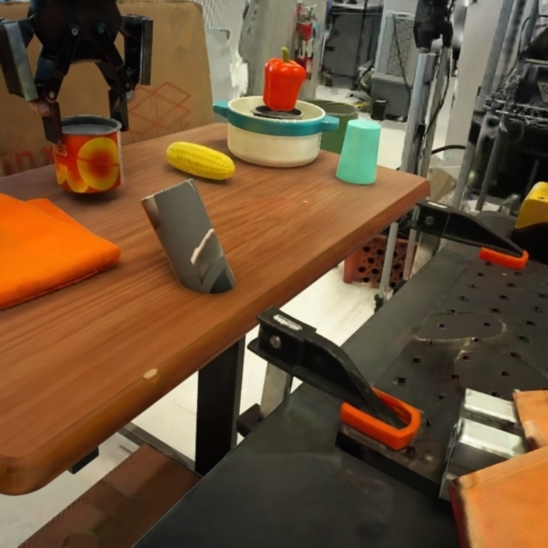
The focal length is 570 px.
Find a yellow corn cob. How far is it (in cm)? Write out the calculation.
Pixel: (182, 160)
Opposite edges: (196, 175), (204, 146)
Span in pixels = √((204 - 196)² + (175 - 146)²) = 30 px
Actual span ≈ 3.4 cm
Depth = focal length × actual span / span in pixels = 570 × 3.4 / 30 = 64.6 cm
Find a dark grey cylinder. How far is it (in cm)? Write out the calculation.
Pixel: (172, 224)
Opposite edges: (166, 189), (211, 293)
Span in pixels = √((211 - 166)² + (293 - 189)²) = 113 px
Actual span ≈ 8.4 cm
Depth = focal length × actual span / span in pixels = 570 × 8.4 / 113 = 42.4 cm
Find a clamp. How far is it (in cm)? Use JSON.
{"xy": [307, 354], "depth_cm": 32.4}
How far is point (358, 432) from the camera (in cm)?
30.5
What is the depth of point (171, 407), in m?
1.41
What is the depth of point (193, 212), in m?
0.42
